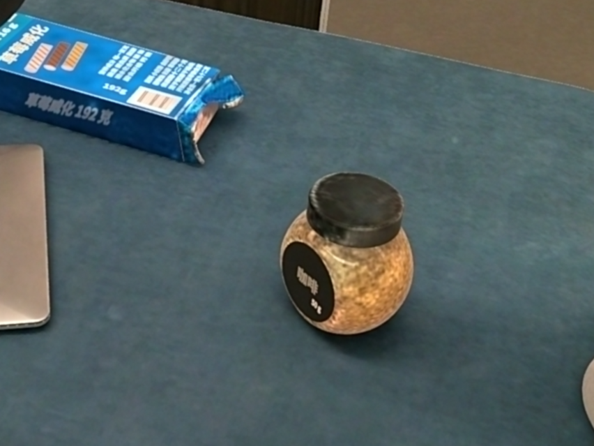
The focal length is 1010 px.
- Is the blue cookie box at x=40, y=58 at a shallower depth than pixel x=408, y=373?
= No
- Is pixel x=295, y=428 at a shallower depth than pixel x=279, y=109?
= Yes
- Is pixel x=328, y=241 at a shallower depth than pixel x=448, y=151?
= Yes
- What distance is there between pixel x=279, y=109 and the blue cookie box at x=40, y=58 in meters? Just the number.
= 0.22
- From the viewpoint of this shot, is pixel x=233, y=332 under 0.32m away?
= No
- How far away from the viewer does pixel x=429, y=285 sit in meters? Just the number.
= 0.77
